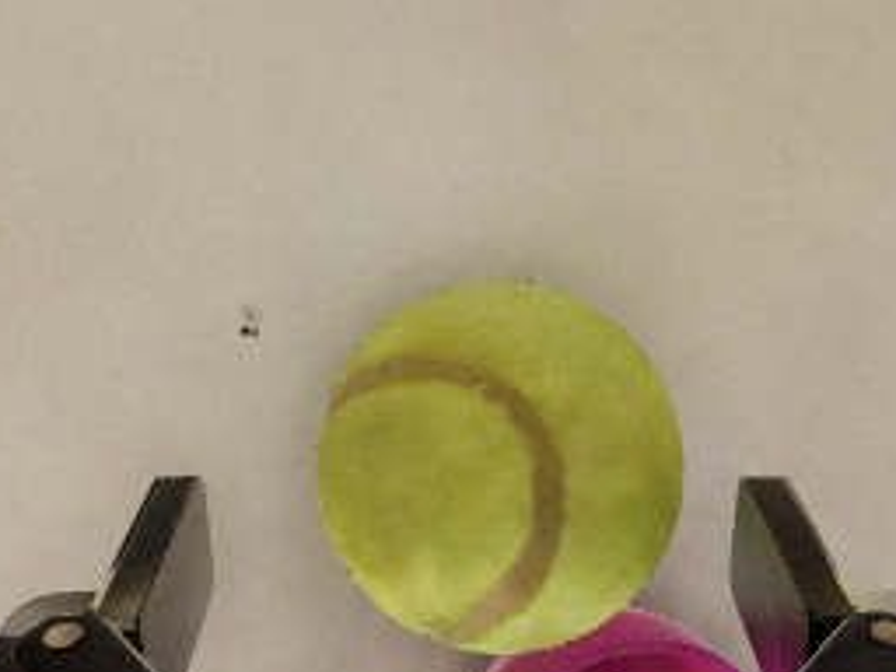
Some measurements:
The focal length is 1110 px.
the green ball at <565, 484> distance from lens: 16 cm
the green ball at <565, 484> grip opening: 6 cm
